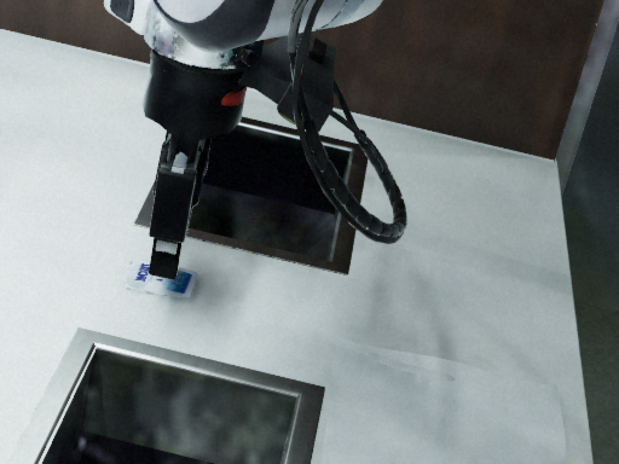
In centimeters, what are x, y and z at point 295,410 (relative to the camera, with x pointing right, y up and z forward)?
(-1.0, -12.7, 104.2)

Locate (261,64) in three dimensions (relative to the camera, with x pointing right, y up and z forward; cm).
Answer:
(-3.5, 12.3, 106.9)

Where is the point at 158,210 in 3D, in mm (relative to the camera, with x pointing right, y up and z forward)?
(-110, 15, 1063)

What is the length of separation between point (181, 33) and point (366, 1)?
0.135 m

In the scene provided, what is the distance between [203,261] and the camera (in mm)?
1210

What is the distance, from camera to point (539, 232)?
4.593 ft

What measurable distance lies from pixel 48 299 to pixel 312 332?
20.5 centimetres

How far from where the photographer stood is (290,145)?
4.888 feet

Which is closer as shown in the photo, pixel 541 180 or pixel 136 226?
pixel 136 226

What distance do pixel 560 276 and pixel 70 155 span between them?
18.12 inches

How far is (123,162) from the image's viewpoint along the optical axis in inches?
53.06

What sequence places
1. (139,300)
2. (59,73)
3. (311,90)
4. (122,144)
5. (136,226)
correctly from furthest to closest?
1. (59,73)
2. (122,144)
3. (136,226)
4. (139,300)
5. (311,90)

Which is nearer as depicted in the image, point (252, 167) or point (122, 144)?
point (122, 144)

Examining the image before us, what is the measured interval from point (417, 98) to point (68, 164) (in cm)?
41.7

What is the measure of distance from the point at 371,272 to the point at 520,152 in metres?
0.378

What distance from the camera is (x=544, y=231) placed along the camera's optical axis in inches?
55.31

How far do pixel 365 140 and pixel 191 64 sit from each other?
0.224 m

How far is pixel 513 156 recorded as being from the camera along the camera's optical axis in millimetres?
1560

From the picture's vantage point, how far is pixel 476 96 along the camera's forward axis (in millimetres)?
1548

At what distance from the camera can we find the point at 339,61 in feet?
5.080

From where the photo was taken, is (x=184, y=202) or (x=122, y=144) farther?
(x=122, y=144)

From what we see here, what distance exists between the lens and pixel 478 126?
156.2 cm

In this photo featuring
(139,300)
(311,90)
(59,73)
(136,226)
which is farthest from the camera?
(59,73)
